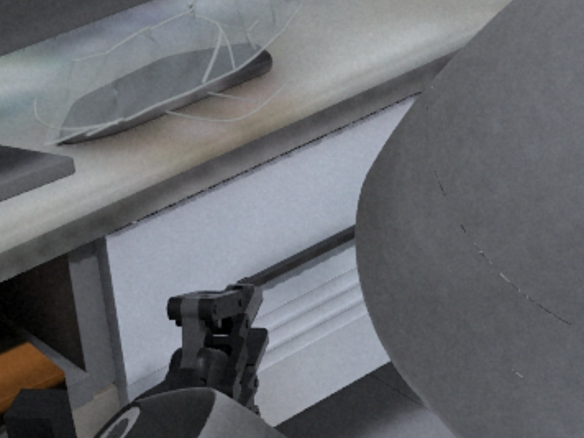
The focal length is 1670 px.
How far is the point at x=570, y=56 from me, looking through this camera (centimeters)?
Close to 45 centimetres.
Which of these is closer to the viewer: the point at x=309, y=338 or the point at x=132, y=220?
The point at x=132, y=220 is nearer the lens.
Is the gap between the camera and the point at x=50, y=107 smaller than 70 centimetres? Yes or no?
no
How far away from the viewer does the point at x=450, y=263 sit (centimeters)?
About 49 centimetres from the camera.
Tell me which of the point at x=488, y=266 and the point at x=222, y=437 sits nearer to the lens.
Closer: the point at x=488, y=266
